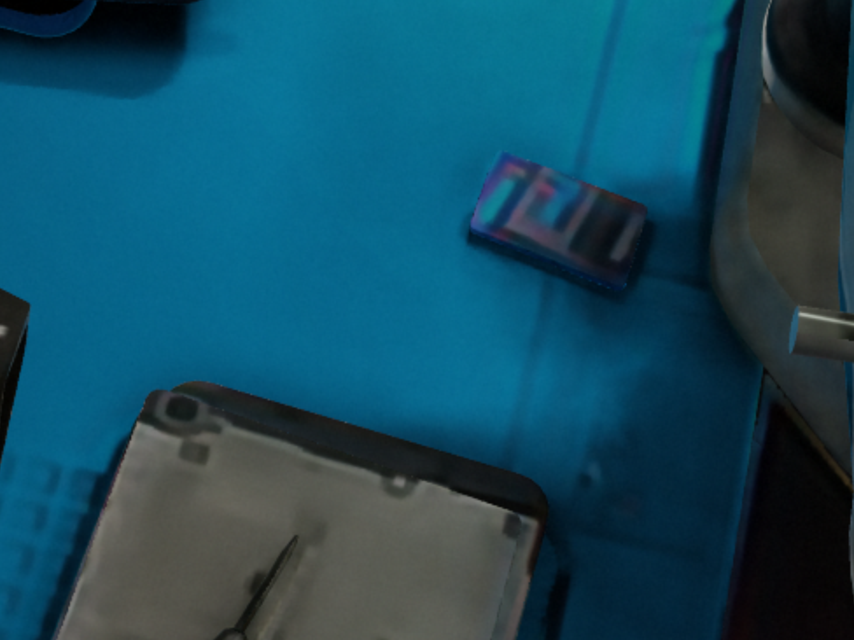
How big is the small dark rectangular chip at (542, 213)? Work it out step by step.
Physical span: about 3.0 cm
Edges: (481, 190), (635, 249)
Apparent span = sqrt((635 - 481)^2 + (249 - 190)^2) = 165 px
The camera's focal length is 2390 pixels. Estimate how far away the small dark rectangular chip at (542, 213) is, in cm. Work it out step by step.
Distance from the camera = focal length * physical span / apparent span = 2390 * 3.0 / 165 = 43.5 cm
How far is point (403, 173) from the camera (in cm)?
44.0
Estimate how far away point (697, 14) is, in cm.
46.4
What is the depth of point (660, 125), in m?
0.452
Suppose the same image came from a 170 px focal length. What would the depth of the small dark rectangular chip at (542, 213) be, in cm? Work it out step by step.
Distance from the camera = focal length * physical span / apparent span = 170 * 3.0 / 165 = 3.1 cm
